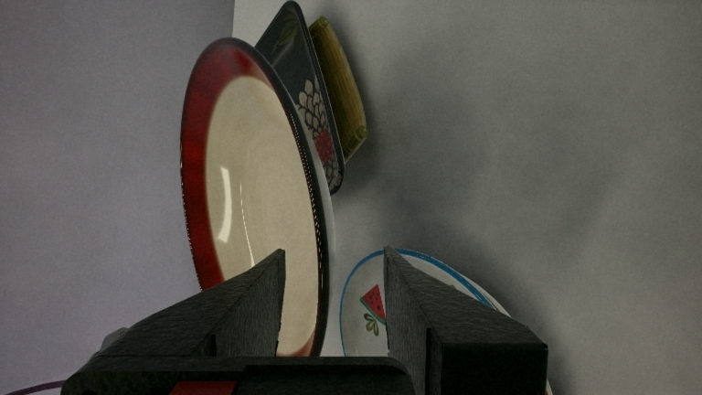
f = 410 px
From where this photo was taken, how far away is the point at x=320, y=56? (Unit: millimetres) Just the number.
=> 414
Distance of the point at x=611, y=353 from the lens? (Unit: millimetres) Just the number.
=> 243
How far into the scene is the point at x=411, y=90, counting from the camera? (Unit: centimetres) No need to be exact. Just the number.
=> 34
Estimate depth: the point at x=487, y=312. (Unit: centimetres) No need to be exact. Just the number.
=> 9
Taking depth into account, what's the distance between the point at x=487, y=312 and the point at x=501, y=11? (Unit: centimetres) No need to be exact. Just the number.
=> 24
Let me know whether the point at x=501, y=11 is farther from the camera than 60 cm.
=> Nope
